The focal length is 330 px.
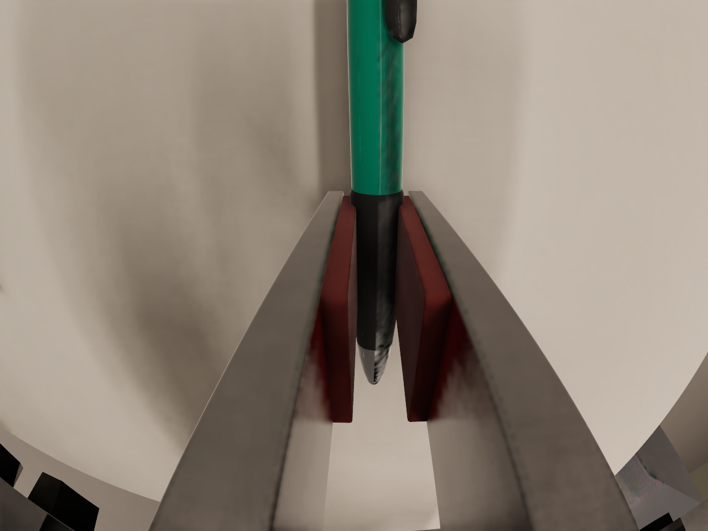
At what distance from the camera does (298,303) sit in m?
0.033

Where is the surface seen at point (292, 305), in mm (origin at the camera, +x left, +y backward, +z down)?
(6, -33, 4)

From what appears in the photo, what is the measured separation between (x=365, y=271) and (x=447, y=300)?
35 millimetres

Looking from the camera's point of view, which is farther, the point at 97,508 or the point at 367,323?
the point at 367,323

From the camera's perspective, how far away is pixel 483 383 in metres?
0.024

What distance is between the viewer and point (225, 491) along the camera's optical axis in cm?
1.5

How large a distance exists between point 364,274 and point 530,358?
4.7 cm

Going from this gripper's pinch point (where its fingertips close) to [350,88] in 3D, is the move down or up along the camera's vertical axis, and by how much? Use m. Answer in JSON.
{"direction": "up", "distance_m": 0.027}

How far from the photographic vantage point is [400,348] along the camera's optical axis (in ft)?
0.194

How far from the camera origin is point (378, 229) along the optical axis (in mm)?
64

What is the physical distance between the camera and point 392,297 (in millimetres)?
73

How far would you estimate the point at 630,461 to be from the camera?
43.0 cm

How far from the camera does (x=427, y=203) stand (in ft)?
0.205

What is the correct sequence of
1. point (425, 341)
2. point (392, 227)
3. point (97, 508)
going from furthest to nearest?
point (392, 227), point (425, 341), point (97, 508)

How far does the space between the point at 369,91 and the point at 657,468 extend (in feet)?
2.929

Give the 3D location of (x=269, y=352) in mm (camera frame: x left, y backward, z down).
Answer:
(7, -26, 7)

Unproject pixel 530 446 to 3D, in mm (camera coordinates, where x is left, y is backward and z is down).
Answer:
(-11, -17, 12)

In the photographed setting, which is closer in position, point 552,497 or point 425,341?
point 552,497

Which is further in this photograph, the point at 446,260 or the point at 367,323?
the point at 367,323

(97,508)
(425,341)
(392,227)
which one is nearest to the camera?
(97,508)

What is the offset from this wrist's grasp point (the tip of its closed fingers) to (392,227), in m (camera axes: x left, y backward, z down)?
(-0.003, 0.013, -0.002)

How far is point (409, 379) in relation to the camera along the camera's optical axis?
0.046 metres

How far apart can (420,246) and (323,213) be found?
0.78 inches

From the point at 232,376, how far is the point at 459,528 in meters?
0.026

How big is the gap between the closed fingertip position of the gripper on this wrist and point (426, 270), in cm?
3.8
